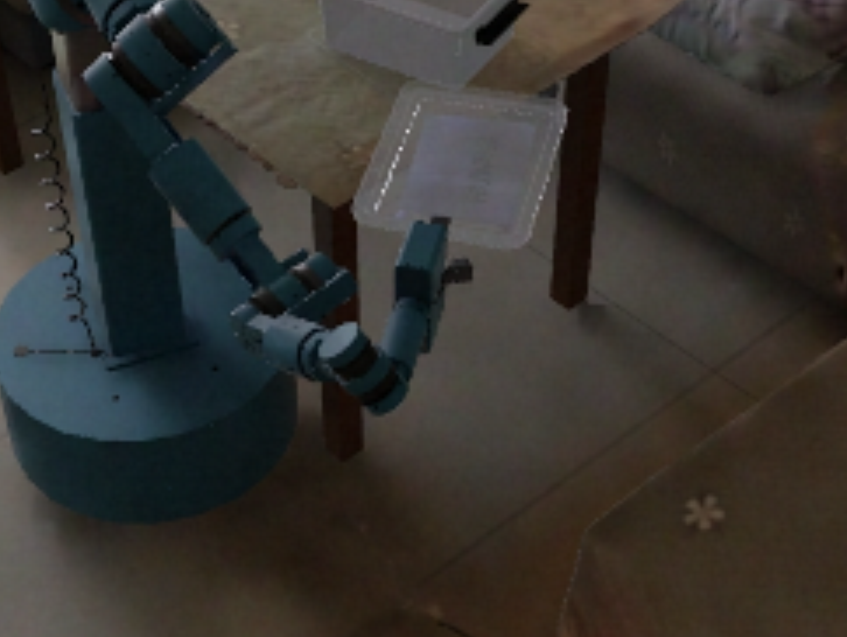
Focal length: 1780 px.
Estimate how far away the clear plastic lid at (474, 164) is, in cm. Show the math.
Physical span: about 23.5 cm
Opposite edges: (375, 148), (549, 177)
Span in the image = sqrt((549 - 375)^2 + (177 - 148)^2) = 176 px
Distance = focal length * physical span / span in the image = 1780 * 23.5 / 176 = 237.7 cm
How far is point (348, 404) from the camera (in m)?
3.26
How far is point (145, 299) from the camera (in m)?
3.12
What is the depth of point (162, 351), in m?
3.20
